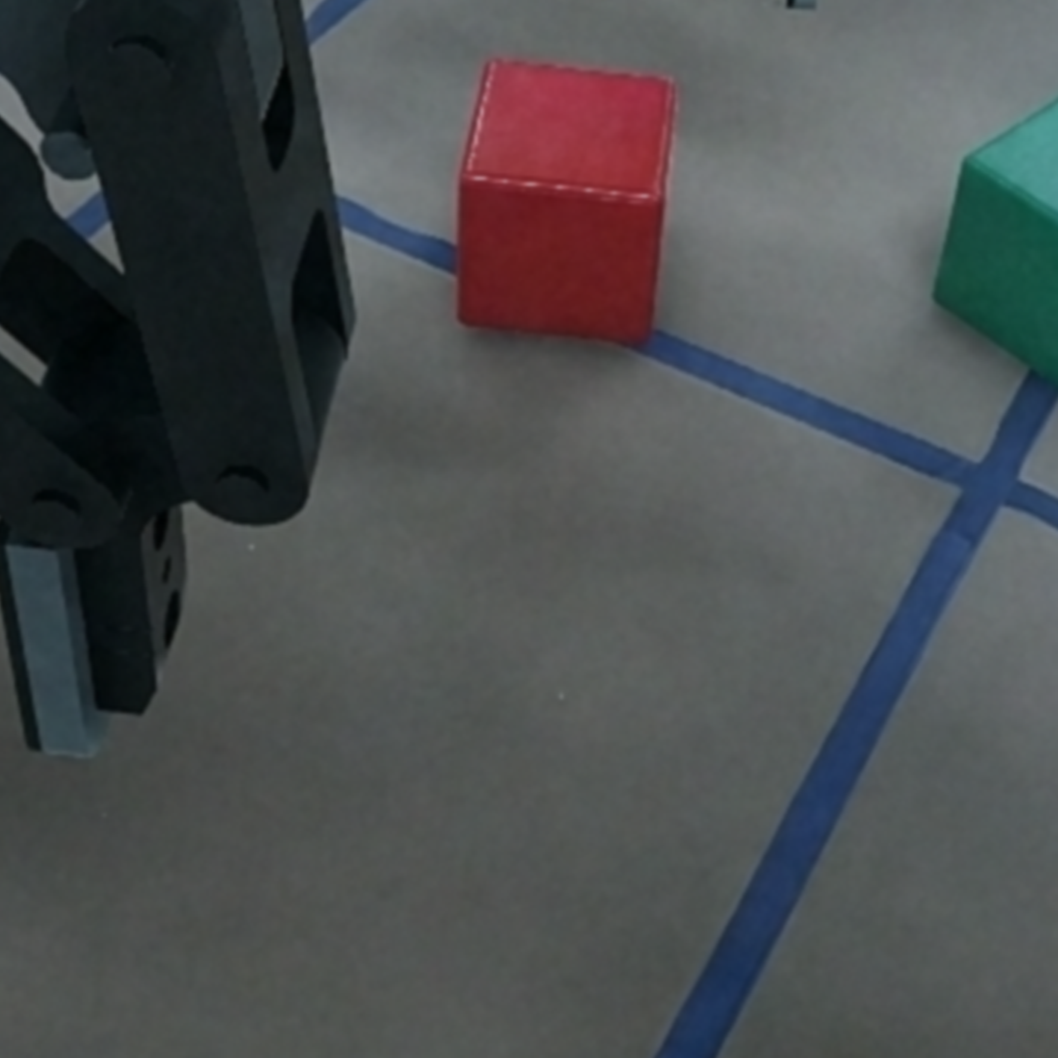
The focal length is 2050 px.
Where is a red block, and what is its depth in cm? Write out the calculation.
Pixel: (543, 157)
Edges: (546, 335), (576, 67)
Apparent size = √((576 − 546)² + (335 − 67)²) = 270 px
Physical size ≈ 6.7 cm
Depth = focal length × physical size ÷ apparent size = 2050 × 6.7 ÷ 270 = 50.9 cm
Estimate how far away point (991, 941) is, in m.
0.41
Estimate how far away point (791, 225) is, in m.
0.56
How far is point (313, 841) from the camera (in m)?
0.41
